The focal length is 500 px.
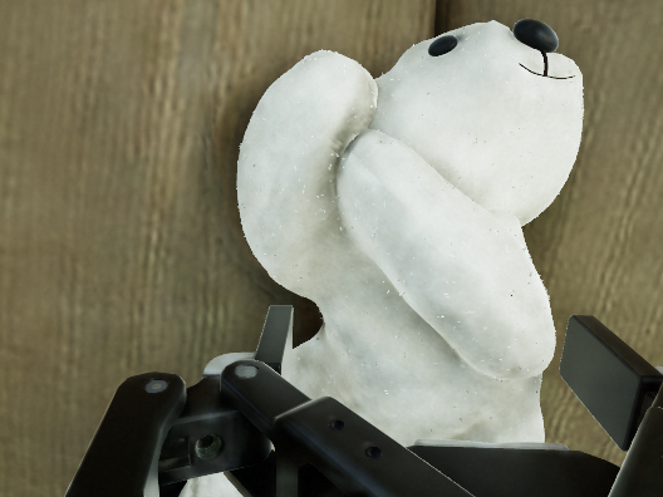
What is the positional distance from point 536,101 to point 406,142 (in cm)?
3.6

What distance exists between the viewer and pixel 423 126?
13.4cm

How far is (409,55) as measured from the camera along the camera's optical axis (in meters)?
0.15

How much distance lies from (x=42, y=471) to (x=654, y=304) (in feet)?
0.77

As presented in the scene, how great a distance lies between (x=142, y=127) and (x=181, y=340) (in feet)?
0.25

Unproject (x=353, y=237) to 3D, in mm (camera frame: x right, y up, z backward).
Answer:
(6, 3, -143)

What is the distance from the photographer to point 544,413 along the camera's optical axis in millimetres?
200

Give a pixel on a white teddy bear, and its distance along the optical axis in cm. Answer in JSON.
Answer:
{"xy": [470, 151], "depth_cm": 13.5}

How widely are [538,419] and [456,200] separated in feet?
0.27

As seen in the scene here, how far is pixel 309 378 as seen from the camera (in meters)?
0.17

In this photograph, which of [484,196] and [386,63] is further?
[386,63]

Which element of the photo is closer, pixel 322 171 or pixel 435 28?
pixel 322 171

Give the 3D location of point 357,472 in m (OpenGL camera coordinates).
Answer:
(0.004, -0.035, -0.079)

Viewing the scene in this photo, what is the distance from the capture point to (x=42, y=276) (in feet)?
0.56

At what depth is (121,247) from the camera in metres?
0.17

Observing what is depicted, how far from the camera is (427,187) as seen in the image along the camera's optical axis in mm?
120

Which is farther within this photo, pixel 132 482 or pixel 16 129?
pixel 16 129

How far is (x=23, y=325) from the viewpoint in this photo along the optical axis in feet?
0.57
